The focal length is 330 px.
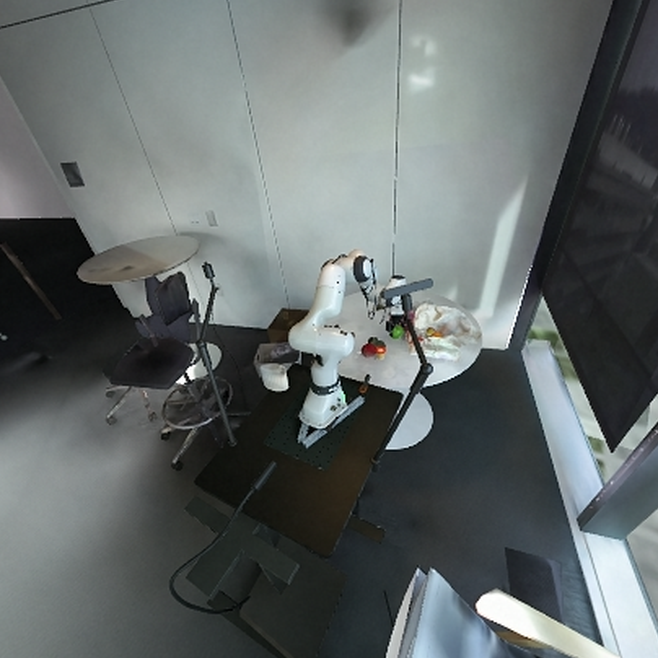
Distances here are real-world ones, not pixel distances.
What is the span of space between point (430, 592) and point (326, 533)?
0.34 metres

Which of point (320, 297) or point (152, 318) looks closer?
point (320, 297)

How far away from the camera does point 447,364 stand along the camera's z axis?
1700 mm

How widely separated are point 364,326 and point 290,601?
146.6cm

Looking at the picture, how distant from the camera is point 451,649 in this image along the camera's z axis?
83.2 cm

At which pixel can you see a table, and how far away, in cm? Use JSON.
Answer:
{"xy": [144, 266], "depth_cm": 235.8}

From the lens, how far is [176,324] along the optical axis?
250.3 cm

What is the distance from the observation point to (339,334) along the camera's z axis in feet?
3.90

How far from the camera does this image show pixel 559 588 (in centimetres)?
147.4

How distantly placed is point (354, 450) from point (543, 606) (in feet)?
3.90

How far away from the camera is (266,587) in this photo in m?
1.47

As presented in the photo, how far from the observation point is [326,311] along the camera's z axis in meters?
1.23

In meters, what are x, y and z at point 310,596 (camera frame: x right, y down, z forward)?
(-0.091, 1.245, 1.423)

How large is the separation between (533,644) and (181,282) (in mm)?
2255

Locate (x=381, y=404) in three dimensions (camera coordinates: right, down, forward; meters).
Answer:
(0.231, 0.345, 1.449)

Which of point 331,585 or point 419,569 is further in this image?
point 331,585

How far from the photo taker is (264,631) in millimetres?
1336

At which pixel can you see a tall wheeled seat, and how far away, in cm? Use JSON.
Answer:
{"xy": [168, 360], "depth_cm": 205.7}

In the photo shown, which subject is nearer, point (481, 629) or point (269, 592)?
point (481, 629)
